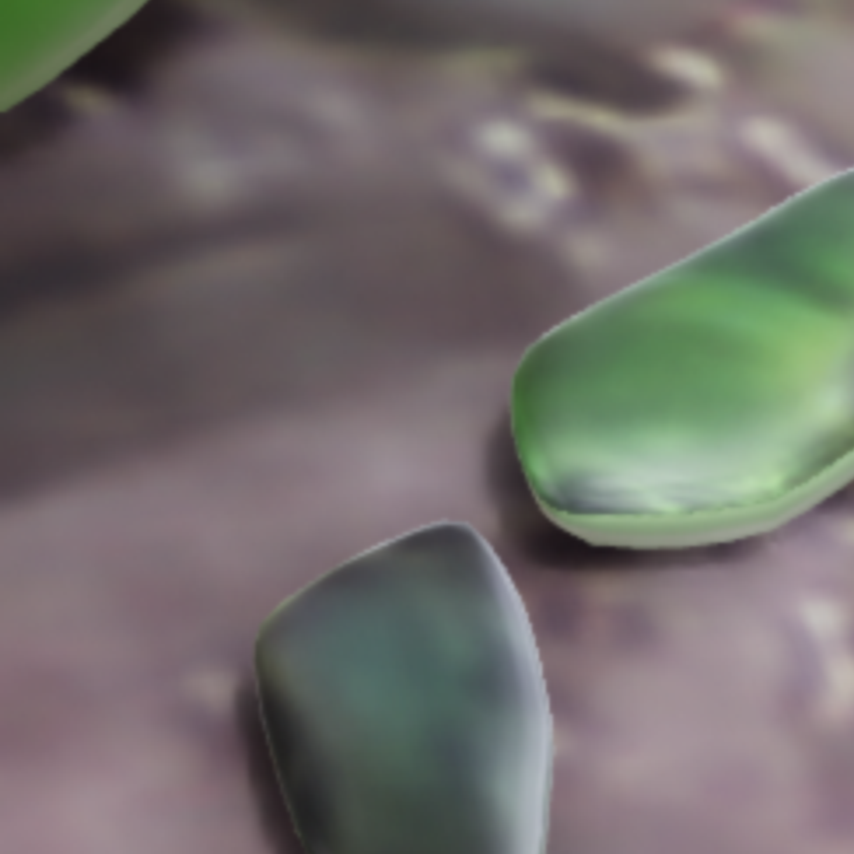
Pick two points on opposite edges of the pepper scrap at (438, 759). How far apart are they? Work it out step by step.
Actual size ≈ 2.3 cm
Edge pixels: (284, 798), (552, 731)
Apparent size = √((552 − 284)² + (798 − 731)²) = 276 px
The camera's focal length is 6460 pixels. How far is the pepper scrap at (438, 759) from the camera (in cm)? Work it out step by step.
Distance = focal length × actual size / apparent size = 6460 × 2.3 / 276 = 53.8 cm
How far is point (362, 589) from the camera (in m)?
0.518
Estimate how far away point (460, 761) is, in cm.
50.5
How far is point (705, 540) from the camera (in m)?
0.536
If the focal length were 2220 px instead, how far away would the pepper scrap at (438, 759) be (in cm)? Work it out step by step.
Distance = focal length × actual size / apparent size = 2220 × 2.3 / 276 = 18.5 cm
